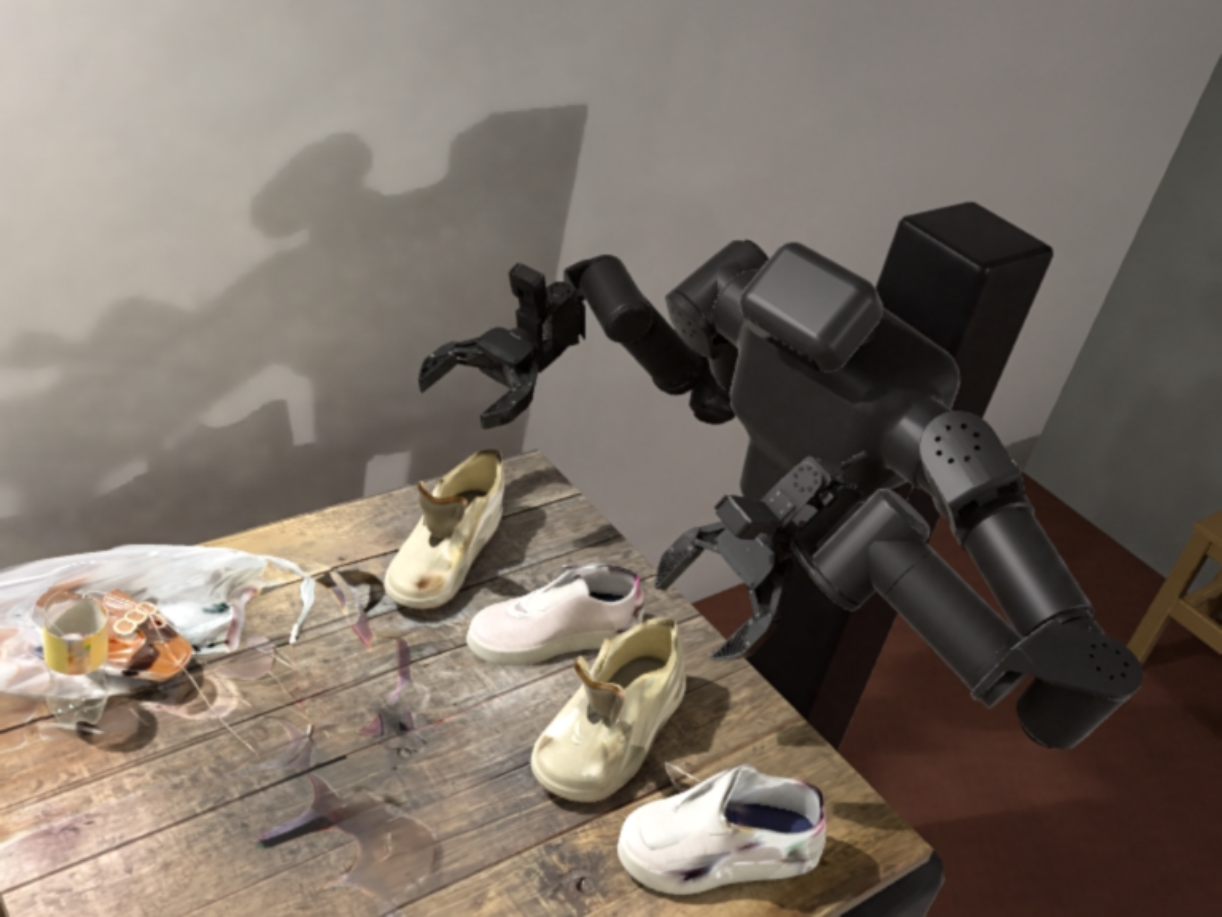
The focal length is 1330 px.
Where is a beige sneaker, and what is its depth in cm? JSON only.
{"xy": [579, 750], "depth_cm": 157.1}
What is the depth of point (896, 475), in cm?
168.5
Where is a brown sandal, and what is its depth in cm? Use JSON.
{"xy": [136, 653], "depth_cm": 158.1}
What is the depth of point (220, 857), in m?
1.433
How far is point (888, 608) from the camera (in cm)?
207.3
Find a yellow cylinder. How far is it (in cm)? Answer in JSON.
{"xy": [69, 672], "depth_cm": 146.5}
